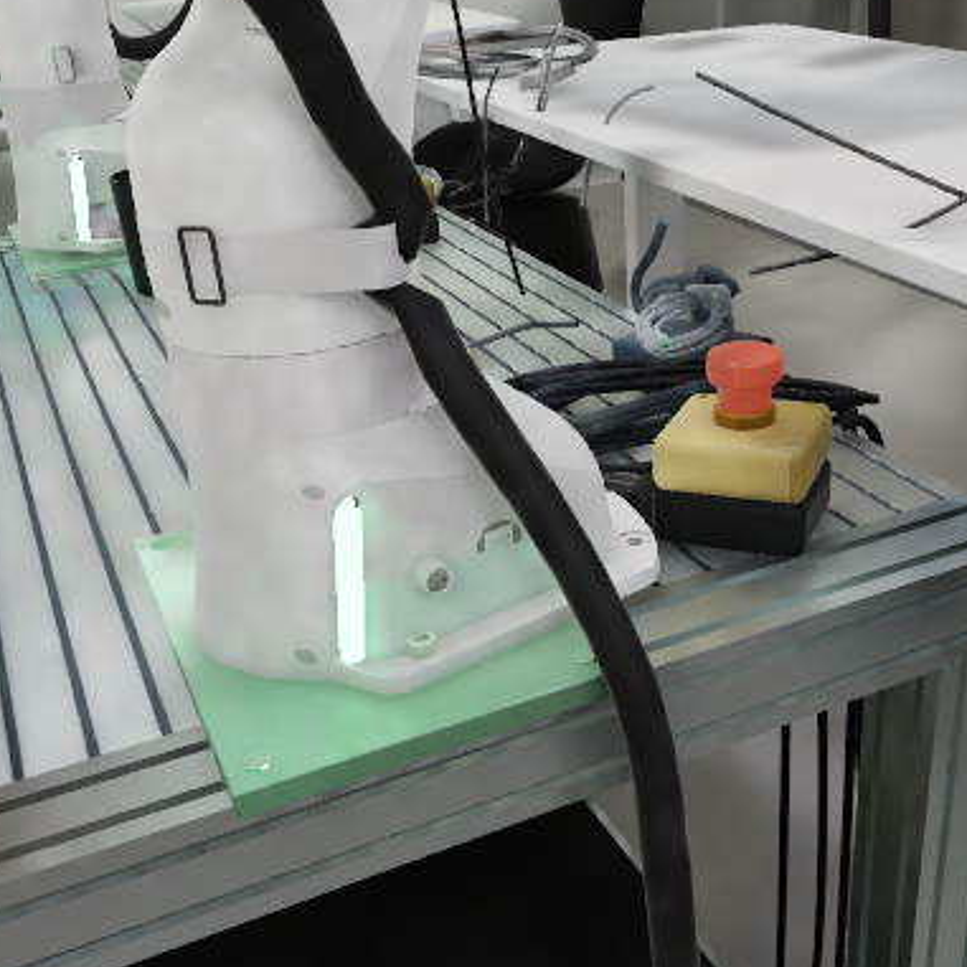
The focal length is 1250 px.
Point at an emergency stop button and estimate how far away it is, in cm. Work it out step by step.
Position in the image: (729, 475)
Edges: (680, 544), (797, 401)
Size in pixels = √((797 - 680)² + (544 - 401)²) = 185 px
True size ≈ 9.7 cm
Depth = focal length × true size / size in pixels = 1250 × 9.7 / 185 = 65.5 cm
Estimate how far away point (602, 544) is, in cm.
60.0
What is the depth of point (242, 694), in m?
0.535
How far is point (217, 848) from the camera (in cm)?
49.6
